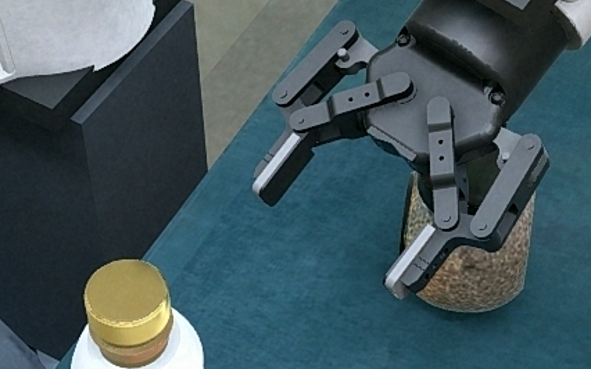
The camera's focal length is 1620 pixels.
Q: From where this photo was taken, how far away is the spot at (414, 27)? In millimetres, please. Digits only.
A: 832
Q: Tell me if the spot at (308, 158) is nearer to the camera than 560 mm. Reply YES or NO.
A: NO
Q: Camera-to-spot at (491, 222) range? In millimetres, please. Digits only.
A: 798
